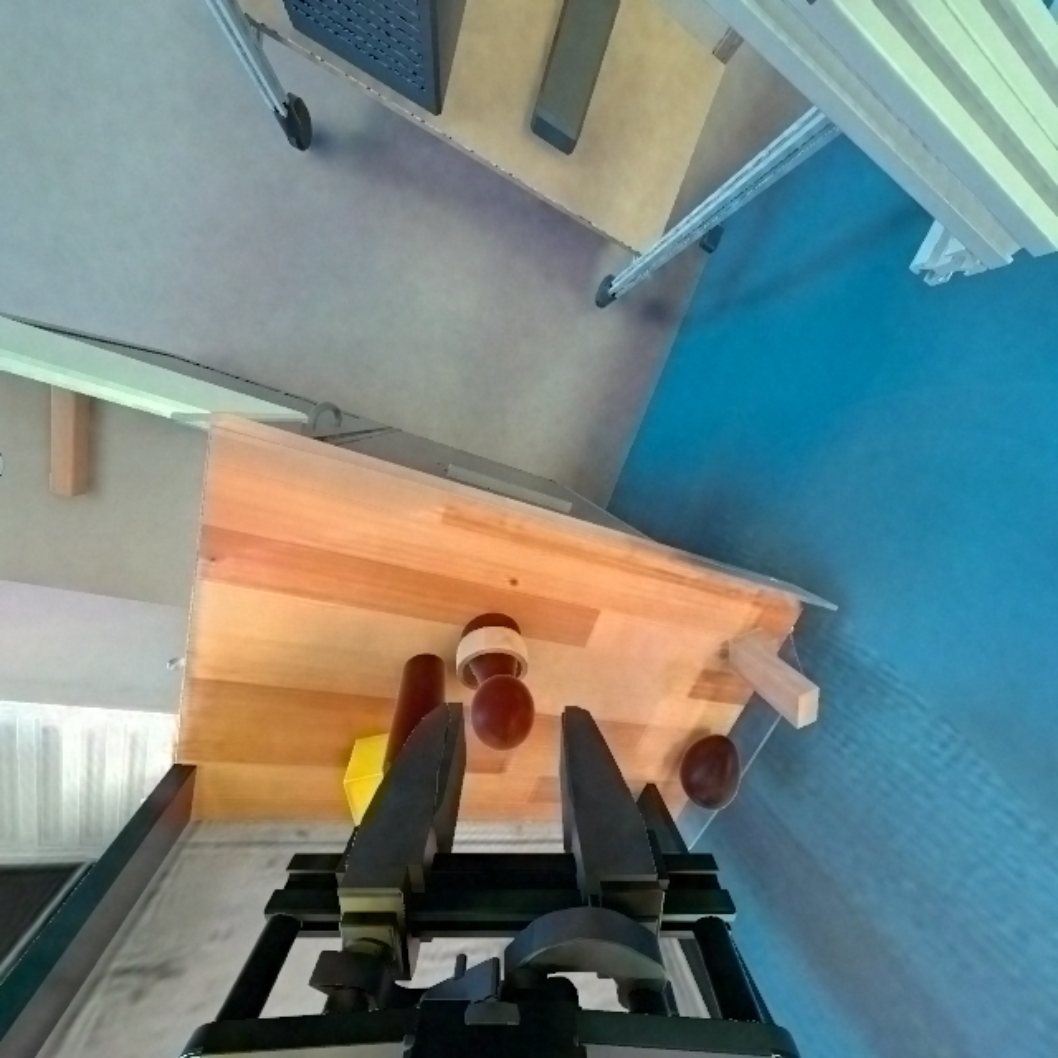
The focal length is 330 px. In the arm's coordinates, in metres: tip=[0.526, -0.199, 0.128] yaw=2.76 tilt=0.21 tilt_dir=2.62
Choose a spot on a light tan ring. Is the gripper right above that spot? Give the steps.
Light tan ring: pixel (490, 640)
Where the gripper would land: (487, 596)
Offset right in the image ≈ -0.001 m
Offset up in the image ≈ -0.012 m
Image right, in the arm's axes = (cos(yaw), sin(yaw)) = (cos(2.76), sin(2.76)) = (-0.928, 0.372)
Image up, in the arm's axes = (-sin(yaw), cos(yaw)) = (-0.372, -0.928)
Move = offset right * image right + offset up * image up = -0.001 * (-0.928, 0.372) + (-0.012) * (-0.372, -0.928) = (0.005, 0.011) m
Goal = tip + move = (0.526, -0.199) + (0.005, 0.011) = (0.531, -0.188) m
Length of the move = sqrt(0.005^2 + 0.011^2) = 0.012 m
Lined up (within 0.02 m)? 0.012 < 0.02, so yes
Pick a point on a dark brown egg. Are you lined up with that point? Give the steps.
Dark brown egg: pixel (714, 789)
Where the gripper would land: (487, 596)
Offset right in the image ≈ 0.162 m
Offset up in the image ≈ -0.164 m
Image right, in the arm's axes = (cos(yaw), sin(yaw)) = (cos(2.76), sin(2.76)) = (-0.928, 0.372)
Image up, in the arm's axes = (-sin(yaw), cos(yaw)) = (-0.372, -0.928)
Move = offset right * image right + offset up * image up = 0.162 * (-0.928, 0.372) + (-0.164) * (-0.372, -0.928) = (-0.089, 0.212) m
Goal = tip + move = (0.526, -0.199) + (-0.089, 0.212) = (0.437, 0.013) m
Length of the move = sqrt((-0.089)^2 + 0.212^2) = 0.230 m
Lined up (within 0.02 m)? 0.230 >= 0.02, so no
